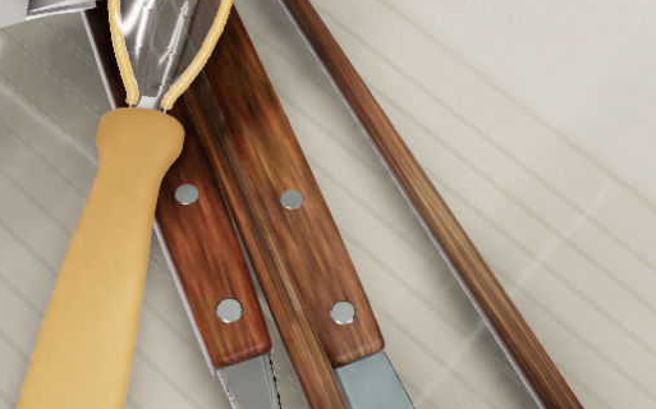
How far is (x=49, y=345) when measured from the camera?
8.48 inches

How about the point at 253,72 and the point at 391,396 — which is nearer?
the point at 391,396

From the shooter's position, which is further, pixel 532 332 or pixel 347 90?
pixel 347 90

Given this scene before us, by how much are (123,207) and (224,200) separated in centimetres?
2.2

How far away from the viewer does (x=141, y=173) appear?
228 millimetres

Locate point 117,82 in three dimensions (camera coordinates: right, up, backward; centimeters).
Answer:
(-4.6, 2.6, -24.6)

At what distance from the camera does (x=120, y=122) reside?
9.12 inches

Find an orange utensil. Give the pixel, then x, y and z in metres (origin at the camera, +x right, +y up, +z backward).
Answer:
(148, 46), at (-0.038, 0.034, -0.243)

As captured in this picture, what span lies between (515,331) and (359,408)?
35mm

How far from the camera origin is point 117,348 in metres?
0.215

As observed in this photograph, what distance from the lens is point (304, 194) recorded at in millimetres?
237

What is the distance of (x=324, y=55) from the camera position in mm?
257

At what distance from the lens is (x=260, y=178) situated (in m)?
0.238

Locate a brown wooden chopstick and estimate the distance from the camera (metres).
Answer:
(531, 350), 0.226 metres

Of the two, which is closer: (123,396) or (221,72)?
(123,396)

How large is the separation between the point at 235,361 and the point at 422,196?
54mm

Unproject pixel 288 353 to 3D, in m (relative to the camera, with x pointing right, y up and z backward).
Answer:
(-0.008, -0.029, -0.220)

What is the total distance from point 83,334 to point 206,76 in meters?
0.065

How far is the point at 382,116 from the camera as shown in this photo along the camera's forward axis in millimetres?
250
